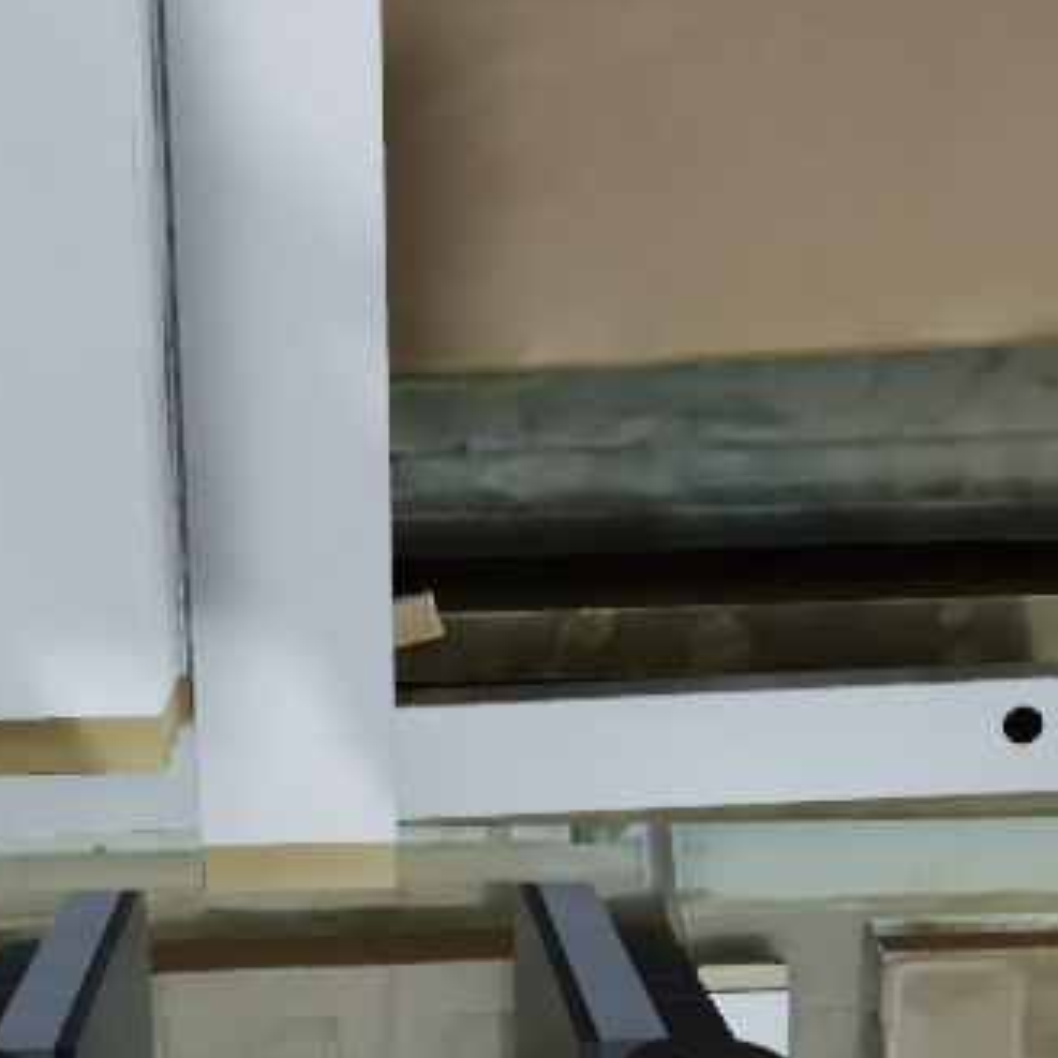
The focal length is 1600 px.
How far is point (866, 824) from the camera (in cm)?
41.0
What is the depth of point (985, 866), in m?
0.412
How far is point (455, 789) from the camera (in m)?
0.315
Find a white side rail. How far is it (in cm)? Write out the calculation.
Pixel: (898, 712)
Opposite edges: (744, 675), (750, 803)
Size in the image = √((750 - 744)² + (803 - 675)²) = 128 px
Physical size ≈ 2.5 cm
Distance = focal length × physical size / size in the image = 1600 × 2.5 / 128 = 31.2 cm
